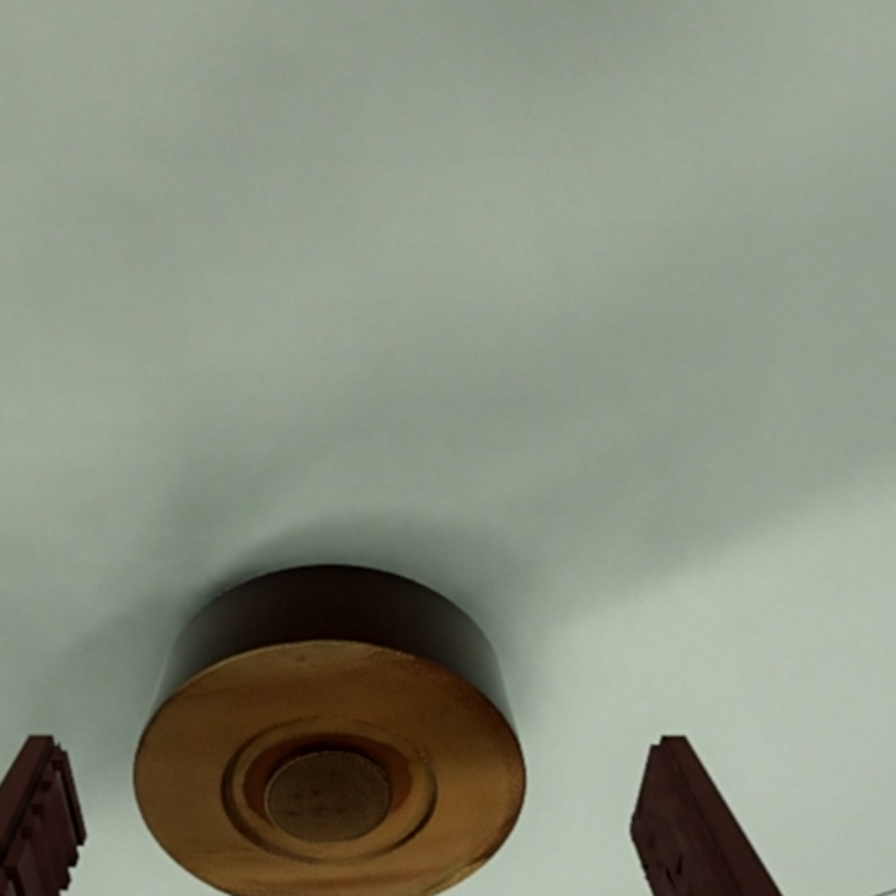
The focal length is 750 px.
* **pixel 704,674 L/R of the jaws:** Right
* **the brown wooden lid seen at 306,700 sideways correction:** 0.009 m left
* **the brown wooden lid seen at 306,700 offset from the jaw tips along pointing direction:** 0.019 m
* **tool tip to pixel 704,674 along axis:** 0.046 m
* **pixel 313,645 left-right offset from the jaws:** 0.008 m left
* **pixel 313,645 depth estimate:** 0.134 m
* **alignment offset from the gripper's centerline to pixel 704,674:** 0.081 m right, 0.017 m down
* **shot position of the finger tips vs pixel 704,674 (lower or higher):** Lower
